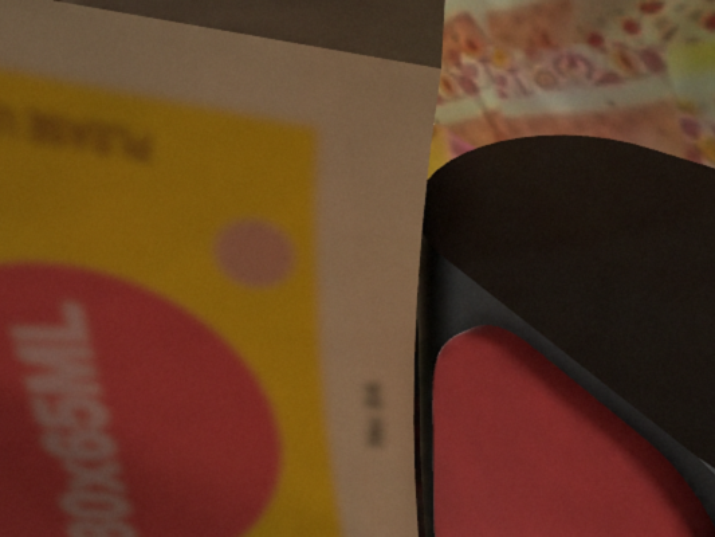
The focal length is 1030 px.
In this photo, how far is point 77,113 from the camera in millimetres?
73

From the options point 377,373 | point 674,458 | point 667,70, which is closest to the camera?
point 674,458

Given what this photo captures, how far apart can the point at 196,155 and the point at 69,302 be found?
0.02 metres

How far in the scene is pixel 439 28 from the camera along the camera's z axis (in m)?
0.07

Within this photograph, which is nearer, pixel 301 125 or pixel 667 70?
pixel 301 125

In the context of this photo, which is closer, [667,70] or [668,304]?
[668,304]

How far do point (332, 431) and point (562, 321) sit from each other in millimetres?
25

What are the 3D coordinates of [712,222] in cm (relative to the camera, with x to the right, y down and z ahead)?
(2.8, -0.4, 8.2)

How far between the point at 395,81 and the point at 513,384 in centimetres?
2.2

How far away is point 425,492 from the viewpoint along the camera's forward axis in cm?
9.9

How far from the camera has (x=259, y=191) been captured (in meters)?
0.08

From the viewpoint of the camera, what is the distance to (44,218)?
0.258 ft

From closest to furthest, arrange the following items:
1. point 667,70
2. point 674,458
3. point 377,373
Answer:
point 674,458 → point 377,373 → point 667,70

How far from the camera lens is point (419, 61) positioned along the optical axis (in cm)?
7.0

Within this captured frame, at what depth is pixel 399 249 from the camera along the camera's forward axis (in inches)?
3.05

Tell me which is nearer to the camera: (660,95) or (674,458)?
(674,458)

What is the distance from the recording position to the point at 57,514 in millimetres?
97

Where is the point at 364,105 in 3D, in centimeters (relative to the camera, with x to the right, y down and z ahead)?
(0.0, -1.1, 7.1)

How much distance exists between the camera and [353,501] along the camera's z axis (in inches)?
3.65

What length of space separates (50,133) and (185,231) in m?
0.01

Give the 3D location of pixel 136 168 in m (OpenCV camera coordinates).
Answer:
(-0.016, -0.007, 0.076)
